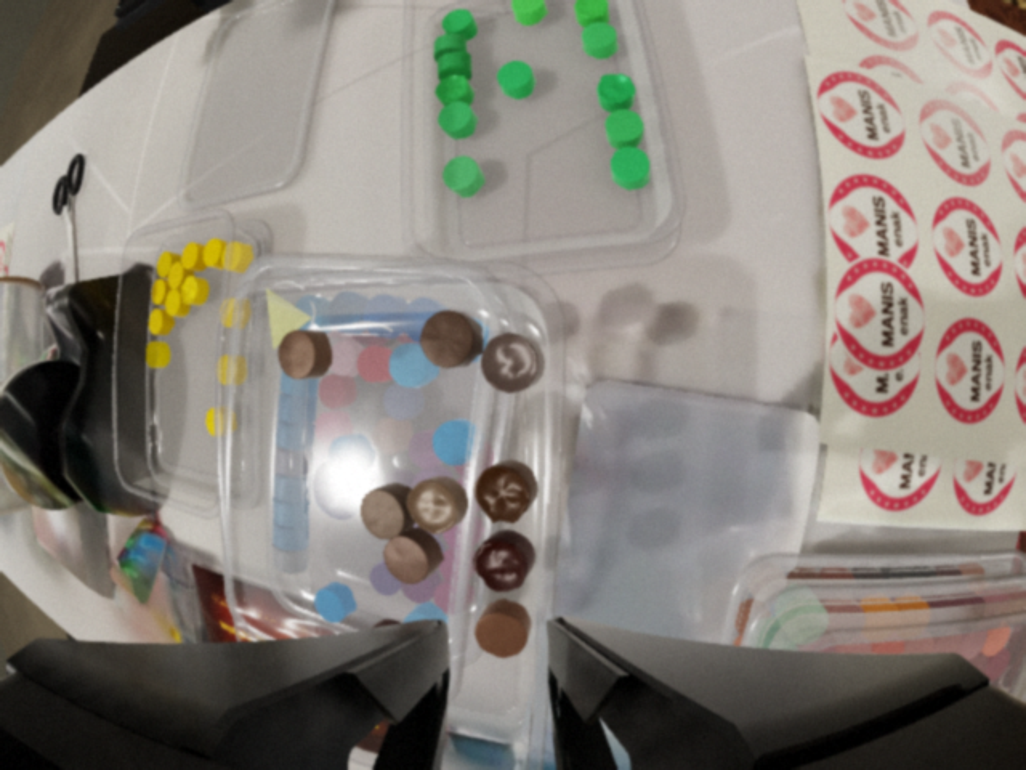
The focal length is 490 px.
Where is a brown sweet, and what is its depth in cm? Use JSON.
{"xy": [513, 555], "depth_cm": 14.3}
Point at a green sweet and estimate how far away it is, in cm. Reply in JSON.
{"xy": [521, 87], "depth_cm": 20.6}
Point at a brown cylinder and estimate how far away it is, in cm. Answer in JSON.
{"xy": [311, 355], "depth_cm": 15.9}
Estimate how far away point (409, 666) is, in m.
0.052
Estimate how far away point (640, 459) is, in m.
0.208
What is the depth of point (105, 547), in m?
0.308
